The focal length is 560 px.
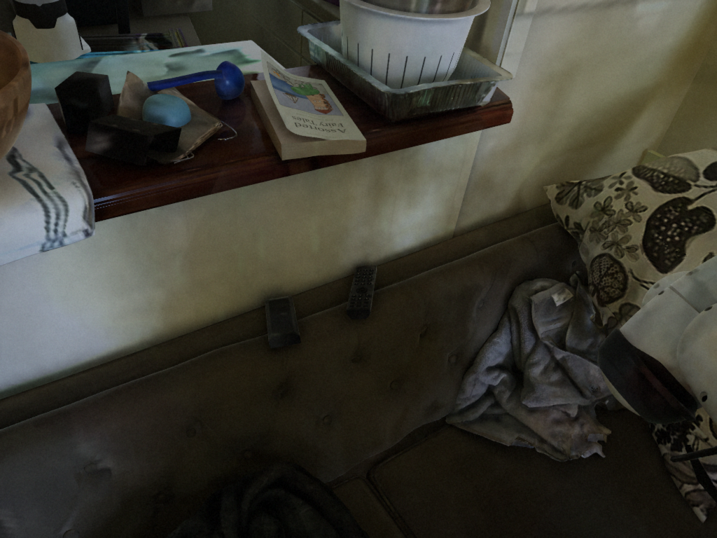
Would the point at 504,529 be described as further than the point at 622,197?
No

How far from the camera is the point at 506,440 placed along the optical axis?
118.9cm

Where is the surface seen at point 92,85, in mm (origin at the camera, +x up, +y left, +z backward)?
(258, 374, -791)

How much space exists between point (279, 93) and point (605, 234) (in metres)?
0.754

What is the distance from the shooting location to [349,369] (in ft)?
3.549

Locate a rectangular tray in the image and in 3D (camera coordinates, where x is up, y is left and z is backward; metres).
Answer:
(472,81), at (0.300, -0.182, -0.900)

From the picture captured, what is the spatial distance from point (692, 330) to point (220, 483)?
0.816 metres

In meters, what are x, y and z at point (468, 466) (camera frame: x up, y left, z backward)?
(-0.413, -0.231, -1.178)

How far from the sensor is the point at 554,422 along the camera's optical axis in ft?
3.950

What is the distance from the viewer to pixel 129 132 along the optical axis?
27.75 inches

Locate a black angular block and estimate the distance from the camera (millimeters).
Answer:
[78, 92], 777 millimeters

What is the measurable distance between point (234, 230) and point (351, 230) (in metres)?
0.252

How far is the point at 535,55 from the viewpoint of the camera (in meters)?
1.078

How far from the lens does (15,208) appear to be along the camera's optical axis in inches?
25.26

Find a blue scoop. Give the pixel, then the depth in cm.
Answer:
[230,74], 86.4 cm

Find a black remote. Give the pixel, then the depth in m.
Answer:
(360, 306), 1.019 m

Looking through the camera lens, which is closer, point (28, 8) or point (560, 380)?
point (560, 380)

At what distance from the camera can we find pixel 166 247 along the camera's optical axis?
34.79 inches

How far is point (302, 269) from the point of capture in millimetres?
1094

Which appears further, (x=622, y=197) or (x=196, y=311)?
(x=622, y=197)

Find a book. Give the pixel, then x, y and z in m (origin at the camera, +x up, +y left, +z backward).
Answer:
(290,106), at (0.237, 0.098, -0.818)

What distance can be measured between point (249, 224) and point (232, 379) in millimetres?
261

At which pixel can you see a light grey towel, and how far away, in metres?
(538, 386), 1.203 metres
